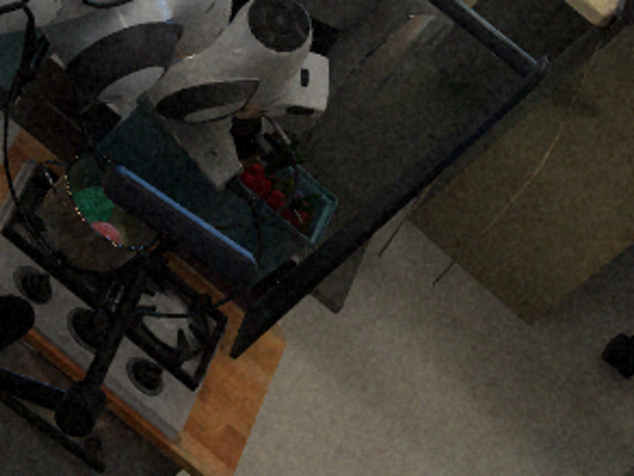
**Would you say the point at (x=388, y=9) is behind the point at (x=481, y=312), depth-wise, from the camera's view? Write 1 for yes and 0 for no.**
0

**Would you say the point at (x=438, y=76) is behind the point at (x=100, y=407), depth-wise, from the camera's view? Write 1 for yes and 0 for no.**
1

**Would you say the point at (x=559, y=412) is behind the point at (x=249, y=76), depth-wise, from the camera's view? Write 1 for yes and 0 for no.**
1

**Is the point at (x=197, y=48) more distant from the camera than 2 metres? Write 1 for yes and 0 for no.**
1

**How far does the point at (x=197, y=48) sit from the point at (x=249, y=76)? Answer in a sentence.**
It's about 0.23 metres.

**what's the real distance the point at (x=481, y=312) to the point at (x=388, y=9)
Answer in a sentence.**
The distance is about 0.99 metres.

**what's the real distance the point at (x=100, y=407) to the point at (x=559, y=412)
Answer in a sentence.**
It comes to 2.26 metres.

